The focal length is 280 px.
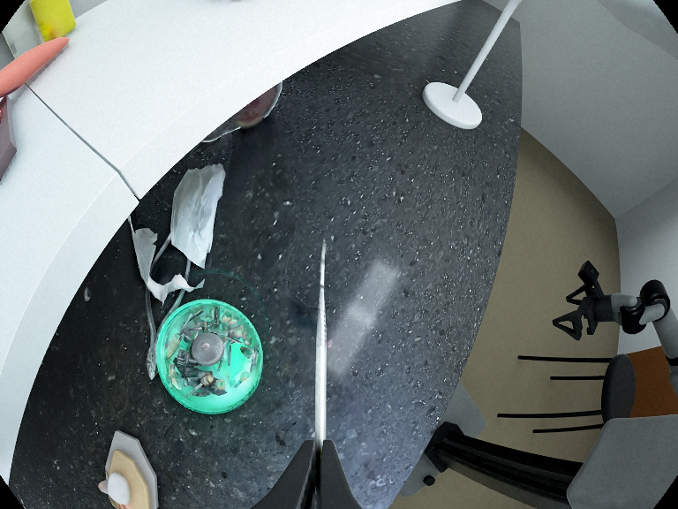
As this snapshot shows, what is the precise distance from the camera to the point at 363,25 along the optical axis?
0.372 feet

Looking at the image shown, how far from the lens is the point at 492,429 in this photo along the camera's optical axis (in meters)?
1.069

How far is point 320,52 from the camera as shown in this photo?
103 millimetres

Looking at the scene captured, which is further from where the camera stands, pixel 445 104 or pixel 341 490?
pixel 445 104

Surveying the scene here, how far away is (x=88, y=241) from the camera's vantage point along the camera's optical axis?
2.05 inches

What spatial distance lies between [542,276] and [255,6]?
1953mm

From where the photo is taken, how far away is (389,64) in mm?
500

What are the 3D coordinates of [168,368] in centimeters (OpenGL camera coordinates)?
(-17.5, -11.6, -23.2)

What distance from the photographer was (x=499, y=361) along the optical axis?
1210 millimetres

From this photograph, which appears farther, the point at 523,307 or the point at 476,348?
the point at 523,307

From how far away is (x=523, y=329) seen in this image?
51.36 inches

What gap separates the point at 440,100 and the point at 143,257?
0.527 meters

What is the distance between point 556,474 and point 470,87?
897 mm

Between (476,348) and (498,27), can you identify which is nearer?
(498,27)

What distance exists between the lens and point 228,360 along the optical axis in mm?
246

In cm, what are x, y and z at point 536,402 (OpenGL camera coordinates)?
(112.5, -84.3, -115.1)

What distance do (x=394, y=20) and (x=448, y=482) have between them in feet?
5.098
